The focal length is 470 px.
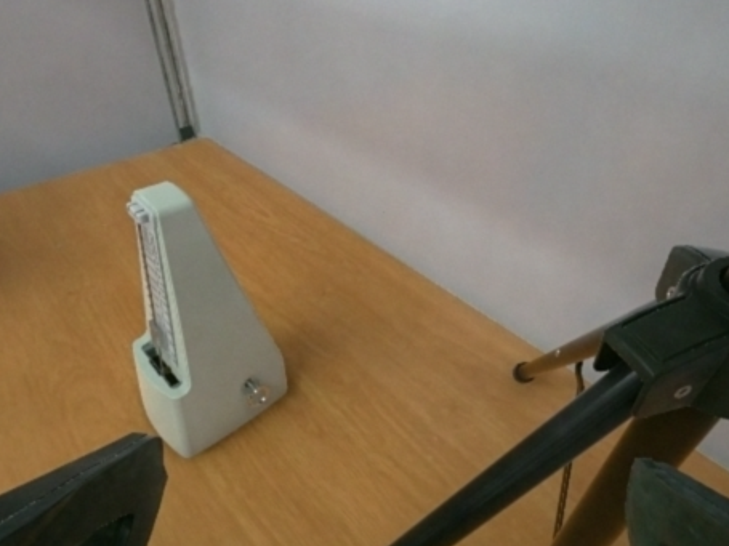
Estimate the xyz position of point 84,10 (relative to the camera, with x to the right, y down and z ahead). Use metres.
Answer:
(-0.425, -0.395, 0.746)

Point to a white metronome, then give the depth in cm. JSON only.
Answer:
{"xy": [188, 356], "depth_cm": 33.0}

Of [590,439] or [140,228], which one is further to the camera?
[140,228]

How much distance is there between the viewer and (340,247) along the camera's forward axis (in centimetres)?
60.5

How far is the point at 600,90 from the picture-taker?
345 mm

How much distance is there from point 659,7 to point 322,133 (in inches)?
15.64

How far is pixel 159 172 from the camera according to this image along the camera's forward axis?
0.767 m

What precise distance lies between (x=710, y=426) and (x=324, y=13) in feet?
1.746

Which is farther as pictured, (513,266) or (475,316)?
(475,316)

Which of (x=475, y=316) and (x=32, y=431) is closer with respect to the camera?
(x=32, y=431)

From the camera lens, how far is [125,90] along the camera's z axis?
0.832 m

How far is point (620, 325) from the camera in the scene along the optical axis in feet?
0.395

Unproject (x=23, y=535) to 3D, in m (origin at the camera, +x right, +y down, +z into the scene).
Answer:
(-0.043, 0.033, 0.058)

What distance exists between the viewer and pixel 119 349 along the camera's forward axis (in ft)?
1.511

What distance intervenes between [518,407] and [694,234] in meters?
0.190

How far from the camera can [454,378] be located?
1.431ft

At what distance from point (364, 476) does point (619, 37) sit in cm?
35.7

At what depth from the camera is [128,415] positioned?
1.312ft
